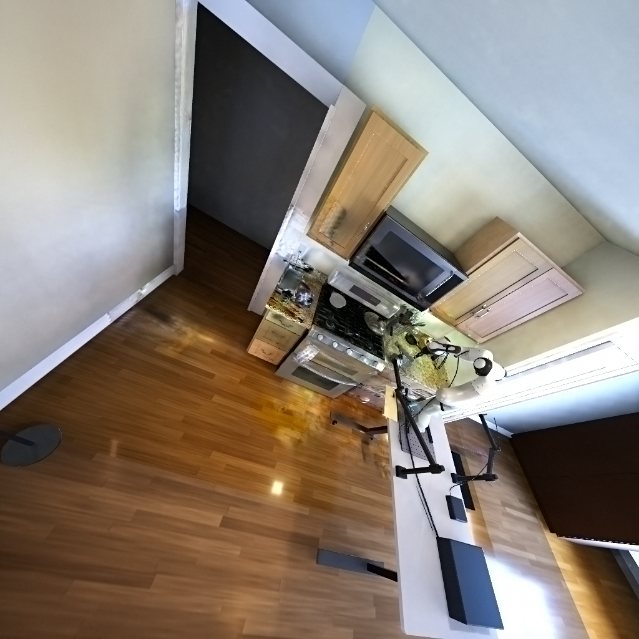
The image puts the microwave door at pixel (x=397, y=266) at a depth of 5 ft.
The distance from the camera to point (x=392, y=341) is 7 ft.
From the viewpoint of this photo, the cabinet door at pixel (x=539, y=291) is 5 ft away.
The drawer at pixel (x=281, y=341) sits 6 ft from the camera.
